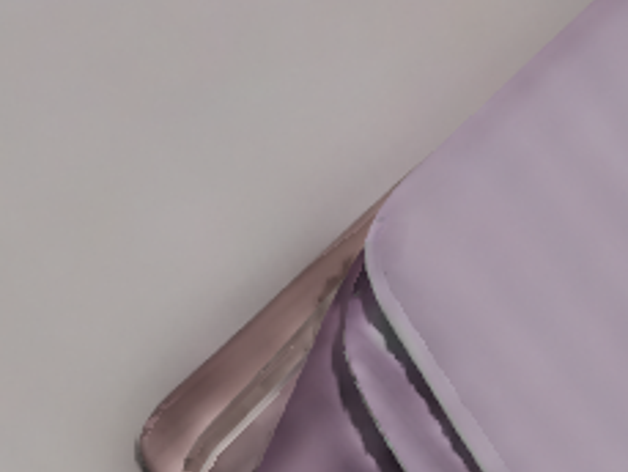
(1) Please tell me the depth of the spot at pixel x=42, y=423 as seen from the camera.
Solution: around 53.1 centimetres
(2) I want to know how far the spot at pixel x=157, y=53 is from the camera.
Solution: around 54.0 centimetres
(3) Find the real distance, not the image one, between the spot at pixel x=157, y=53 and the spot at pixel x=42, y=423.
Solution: around 4.4 centimetres
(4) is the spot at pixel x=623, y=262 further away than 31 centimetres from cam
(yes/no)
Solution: yes
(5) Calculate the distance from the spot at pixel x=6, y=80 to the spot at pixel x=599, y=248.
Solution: around 8.8 centimetres
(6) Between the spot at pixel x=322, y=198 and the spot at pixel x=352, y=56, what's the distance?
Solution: around 1.7 centimetres
